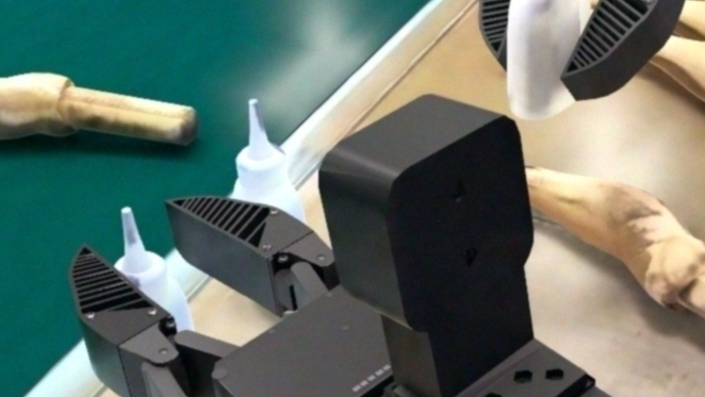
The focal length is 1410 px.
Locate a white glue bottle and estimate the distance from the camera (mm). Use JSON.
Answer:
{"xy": [547, 10], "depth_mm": 539}

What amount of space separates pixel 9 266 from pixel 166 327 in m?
0.22

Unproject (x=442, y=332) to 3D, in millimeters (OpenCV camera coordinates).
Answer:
(23, 35, 368)

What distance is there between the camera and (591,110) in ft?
2.44

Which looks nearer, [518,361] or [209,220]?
[518,361]

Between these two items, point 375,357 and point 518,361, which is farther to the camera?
point 375,357

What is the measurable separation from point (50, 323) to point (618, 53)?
0.28 m

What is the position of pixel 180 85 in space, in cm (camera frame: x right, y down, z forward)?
(-9.7, -6.4, 79.8)

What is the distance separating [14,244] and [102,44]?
0.19 metres

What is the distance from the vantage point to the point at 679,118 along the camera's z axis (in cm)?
72.9

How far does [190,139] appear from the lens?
738mm

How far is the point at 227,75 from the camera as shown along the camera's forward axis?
80.4 centimetres

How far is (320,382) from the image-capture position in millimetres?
430

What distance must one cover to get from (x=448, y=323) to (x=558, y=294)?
0.27 m

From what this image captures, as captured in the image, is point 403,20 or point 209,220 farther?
point 403,20

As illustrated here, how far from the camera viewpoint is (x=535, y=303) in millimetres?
622

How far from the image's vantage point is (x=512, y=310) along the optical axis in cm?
38.4

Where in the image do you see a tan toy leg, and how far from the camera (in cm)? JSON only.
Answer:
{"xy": [693, 265], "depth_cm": 58.5}

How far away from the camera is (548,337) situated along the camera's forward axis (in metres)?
0.60
